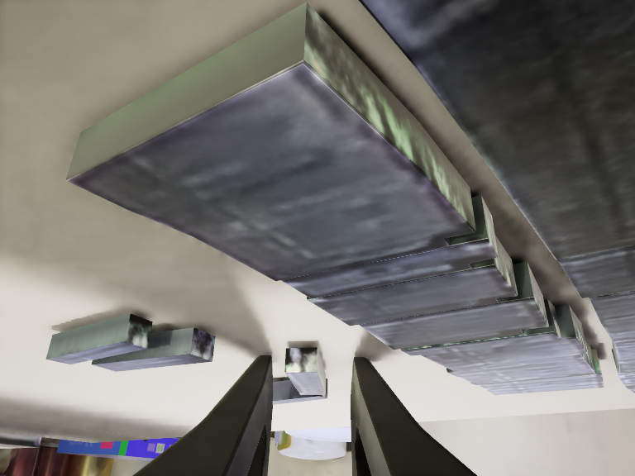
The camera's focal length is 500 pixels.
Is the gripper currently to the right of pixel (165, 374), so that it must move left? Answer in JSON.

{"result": true}

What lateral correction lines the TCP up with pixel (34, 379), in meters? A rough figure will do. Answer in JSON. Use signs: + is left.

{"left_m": 0.08}

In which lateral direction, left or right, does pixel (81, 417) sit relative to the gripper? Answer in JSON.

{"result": "left"}

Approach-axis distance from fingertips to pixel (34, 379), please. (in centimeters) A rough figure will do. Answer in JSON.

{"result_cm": 2}

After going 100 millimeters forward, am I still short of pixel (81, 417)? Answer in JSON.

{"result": false}

